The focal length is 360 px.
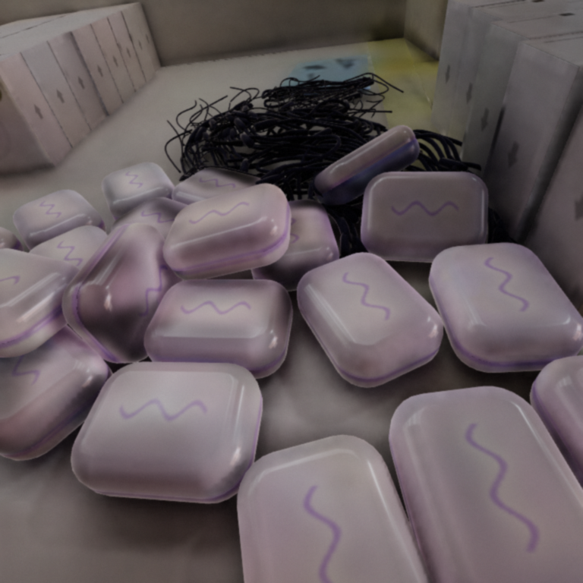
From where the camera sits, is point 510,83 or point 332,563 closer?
point 332,563

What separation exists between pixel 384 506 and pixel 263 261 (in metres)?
0.105

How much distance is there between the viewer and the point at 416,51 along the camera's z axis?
504 millimetres

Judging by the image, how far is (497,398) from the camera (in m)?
0.114

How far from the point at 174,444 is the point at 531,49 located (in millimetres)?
215

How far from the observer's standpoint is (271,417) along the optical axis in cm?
14.4

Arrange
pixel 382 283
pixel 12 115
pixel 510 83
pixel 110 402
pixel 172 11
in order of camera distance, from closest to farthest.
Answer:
pixel 110 402, pixel 382 283, pixel 510 83, pixel 12 115, pixel 172 11

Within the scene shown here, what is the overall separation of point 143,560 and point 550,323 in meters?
0.160

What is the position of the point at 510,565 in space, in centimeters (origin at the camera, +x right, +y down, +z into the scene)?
(5.1, 6.4, 8.5)

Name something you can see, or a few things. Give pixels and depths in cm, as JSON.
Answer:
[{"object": "box", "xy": [102, 74], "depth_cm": 44.3}, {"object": "lilac case", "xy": [494, 303], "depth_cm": 14.1}]

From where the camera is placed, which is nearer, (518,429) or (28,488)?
(518,429)

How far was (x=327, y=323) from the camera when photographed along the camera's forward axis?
146 mm

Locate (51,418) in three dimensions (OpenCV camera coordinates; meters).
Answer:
(-0.089, 0.047, 0.134)

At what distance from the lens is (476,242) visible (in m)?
0.175

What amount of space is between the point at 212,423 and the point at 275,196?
10.5 centimetres

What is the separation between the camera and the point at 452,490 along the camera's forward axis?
0.097m

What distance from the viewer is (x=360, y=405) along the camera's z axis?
5.63 inches

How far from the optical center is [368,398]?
14.5cm
